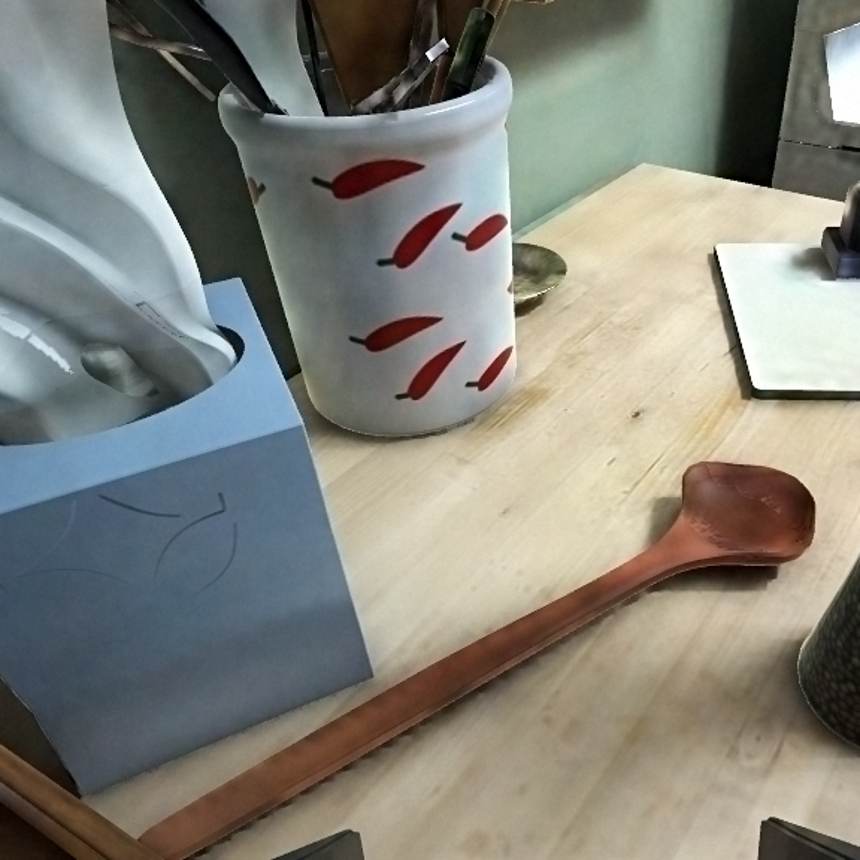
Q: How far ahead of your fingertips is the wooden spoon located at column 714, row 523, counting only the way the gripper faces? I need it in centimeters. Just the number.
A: 21.6
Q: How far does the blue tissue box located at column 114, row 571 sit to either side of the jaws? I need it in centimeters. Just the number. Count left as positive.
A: 13.3
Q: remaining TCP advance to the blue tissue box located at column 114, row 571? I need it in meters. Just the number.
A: 0.096
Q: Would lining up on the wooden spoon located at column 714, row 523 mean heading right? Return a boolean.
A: True
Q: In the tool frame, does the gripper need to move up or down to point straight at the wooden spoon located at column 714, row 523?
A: down
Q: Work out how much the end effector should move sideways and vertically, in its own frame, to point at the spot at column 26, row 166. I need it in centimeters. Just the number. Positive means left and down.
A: 15.0, -11.1
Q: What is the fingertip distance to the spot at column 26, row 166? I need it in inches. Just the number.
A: 8.9
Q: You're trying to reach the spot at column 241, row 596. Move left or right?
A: left
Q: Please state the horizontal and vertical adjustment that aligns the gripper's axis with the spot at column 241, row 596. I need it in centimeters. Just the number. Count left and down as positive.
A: 10.5, 2.6
